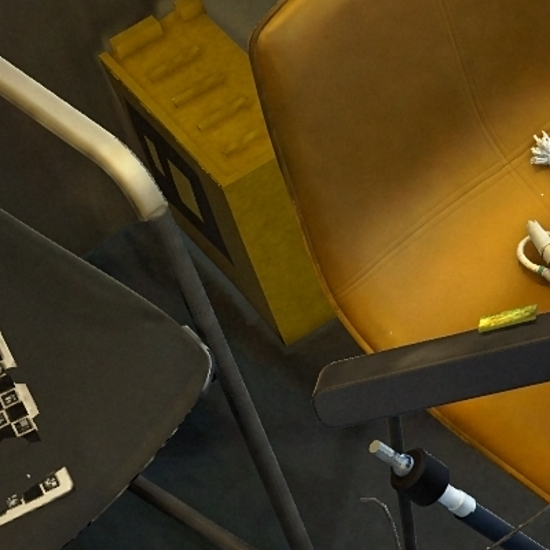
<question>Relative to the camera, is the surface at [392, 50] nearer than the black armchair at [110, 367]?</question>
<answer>Yes</answer>
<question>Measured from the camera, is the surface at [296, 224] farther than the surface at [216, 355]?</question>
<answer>Yes</answer>
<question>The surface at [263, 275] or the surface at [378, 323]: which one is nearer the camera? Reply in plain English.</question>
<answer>the surface at [378, 323]</answer>
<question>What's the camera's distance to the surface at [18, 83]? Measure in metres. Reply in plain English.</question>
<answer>Its depth is about 2.64 meters.</answer>
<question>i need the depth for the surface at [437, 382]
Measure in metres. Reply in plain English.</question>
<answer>Estimated at 1.58 meters.</answer>
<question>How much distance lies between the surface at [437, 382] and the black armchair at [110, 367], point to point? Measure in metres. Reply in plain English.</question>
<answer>My estimate is 1.07 meters.</answer>
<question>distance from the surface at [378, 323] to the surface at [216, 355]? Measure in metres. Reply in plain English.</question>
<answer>0.47 meters or so.</answer>
